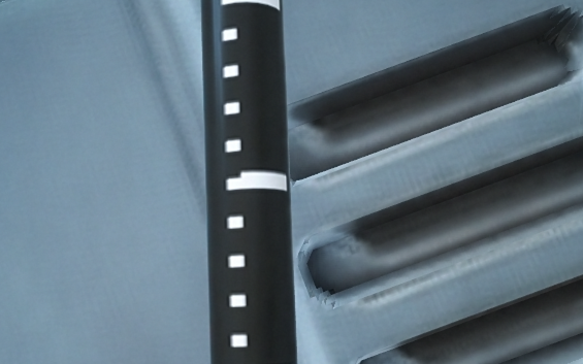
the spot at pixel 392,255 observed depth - 21.0 centimeters
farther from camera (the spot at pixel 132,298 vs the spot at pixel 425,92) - the spot at pixel 425,92
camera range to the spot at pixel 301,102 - 20.2 centimeters
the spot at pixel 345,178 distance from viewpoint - 19.7 centimeters
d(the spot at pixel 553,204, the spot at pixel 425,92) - 5.4 centimeters
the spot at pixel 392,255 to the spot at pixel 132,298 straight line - 8.2 centimeters
